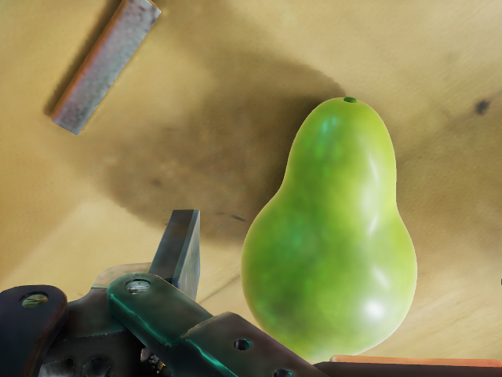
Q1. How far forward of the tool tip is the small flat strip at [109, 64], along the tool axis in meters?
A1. 0.035 m ahead.

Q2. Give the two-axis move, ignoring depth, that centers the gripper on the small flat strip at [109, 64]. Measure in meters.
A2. 0.075 m left and 0.041 m up.

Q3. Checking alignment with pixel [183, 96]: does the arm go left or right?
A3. Left for pixel [183, 96].

